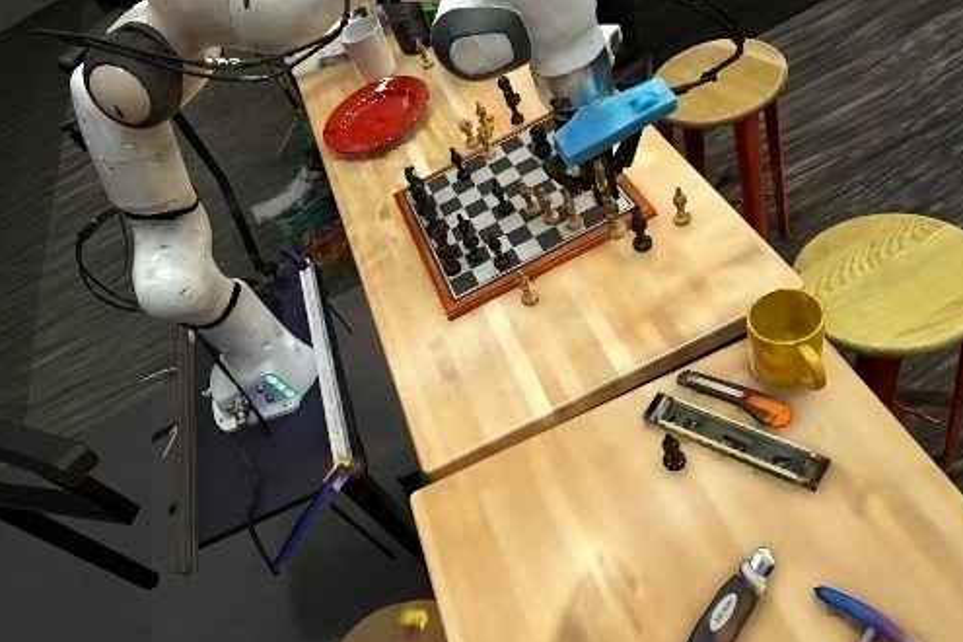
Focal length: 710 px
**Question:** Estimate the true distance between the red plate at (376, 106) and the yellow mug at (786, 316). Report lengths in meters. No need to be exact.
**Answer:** 1.1 metres

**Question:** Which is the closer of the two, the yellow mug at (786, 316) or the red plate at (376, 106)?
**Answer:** the yellow mug

